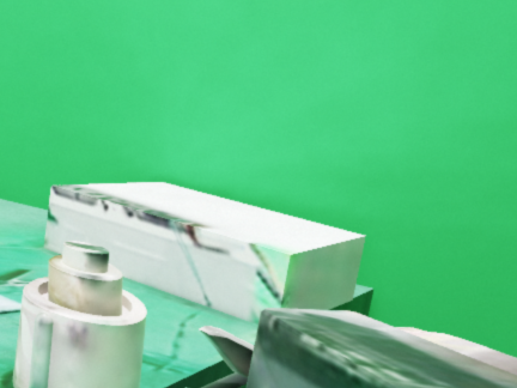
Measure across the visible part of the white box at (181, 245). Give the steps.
True size ≈ 28.2 cm
Endpoints: (47, 210), (353, 291)
Size in pixels = √((353 - 47)² + (291 - 210)²) = 317 px
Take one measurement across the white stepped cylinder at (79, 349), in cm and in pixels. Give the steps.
True size ≈ 6.6 cm
Endpoints: (16, 342), (142, 356)
Size in pixels = √((142 - 16)² + (356 - 342)²) = 127 px
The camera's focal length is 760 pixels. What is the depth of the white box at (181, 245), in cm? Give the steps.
Distance = focal length × true size / size in pixels = 760 × 28.2 / 317 = 67.6 cm
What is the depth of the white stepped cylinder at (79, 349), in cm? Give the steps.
Distance = focal length × true size / size in pixels = 760 × 6.6 / 127 = 39.5 cm
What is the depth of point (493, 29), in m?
0.676
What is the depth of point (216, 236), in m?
0.596
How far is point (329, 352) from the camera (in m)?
0.376
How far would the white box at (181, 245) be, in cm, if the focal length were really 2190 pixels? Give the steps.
Distance = focal length × true size / size in pixels = 2190 × 28.2 / 317 = 194.8 cm
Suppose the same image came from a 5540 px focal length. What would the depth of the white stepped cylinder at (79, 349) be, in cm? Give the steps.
Distance = focal length × true size / size in pixels = 5540 × 6.6 / 127 = 287.9 cm
